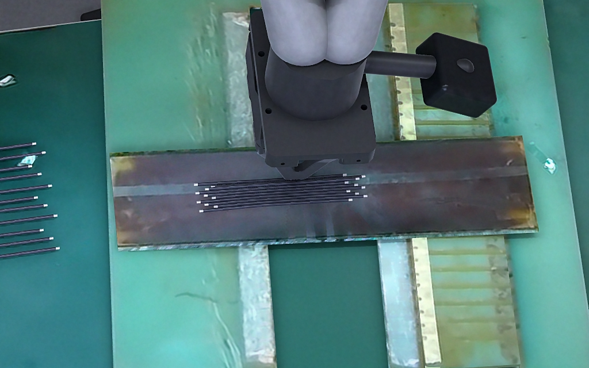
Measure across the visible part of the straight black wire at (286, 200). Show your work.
Real size ~ 9.7 cm
Endpoints: (213, 206), (366, 195)
Size in the image = sqrt((366 - 213)**2 + (206 - 195)**2) = 153 px
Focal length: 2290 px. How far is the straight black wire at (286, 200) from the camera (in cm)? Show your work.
Depth = focal length * real size / size in the image = 2290 * 9.7 / 153 = 145.2 cm
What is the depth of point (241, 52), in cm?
150.5
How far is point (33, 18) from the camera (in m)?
2.16
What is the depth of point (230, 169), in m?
1.45
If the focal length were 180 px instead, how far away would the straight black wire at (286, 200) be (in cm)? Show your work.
Depth = focal length * real size / size in the image = 180 * 9.7 / 153 = 11.4 cm
